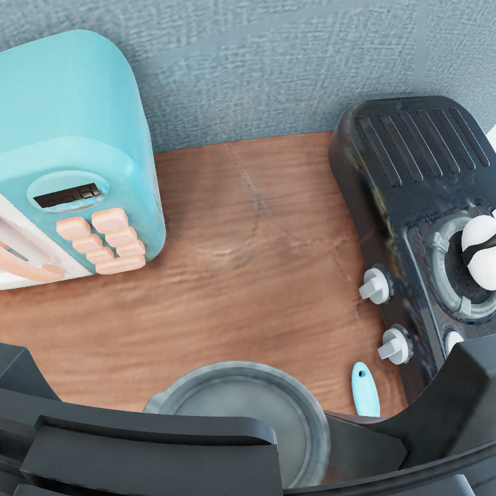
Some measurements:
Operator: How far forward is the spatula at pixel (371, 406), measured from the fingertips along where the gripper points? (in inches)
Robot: 2.0 in
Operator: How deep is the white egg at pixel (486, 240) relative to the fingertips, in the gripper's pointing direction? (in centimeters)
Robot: 6.6 cm
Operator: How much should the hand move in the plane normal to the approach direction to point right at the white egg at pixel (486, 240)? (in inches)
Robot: 6.8 in to the right, 2.4 in up
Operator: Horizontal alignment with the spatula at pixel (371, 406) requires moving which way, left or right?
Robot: right
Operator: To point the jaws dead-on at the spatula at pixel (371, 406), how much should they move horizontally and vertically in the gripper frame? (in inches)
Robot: 4.0 in to the right, 2.4 in down
